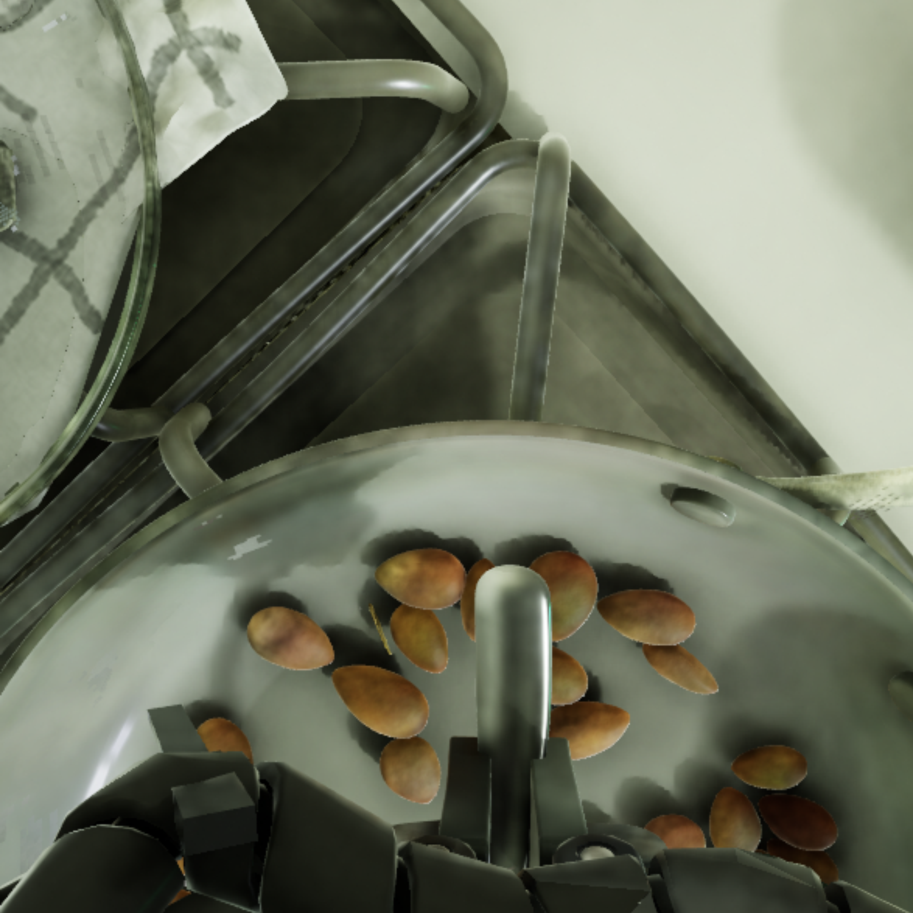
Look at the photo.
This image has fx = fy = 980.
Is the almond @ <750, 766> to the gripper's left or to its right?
right
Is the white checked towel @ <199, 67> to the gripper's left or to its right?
left
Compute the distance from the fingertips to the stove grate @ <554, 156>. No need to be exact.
roughly 0.12m
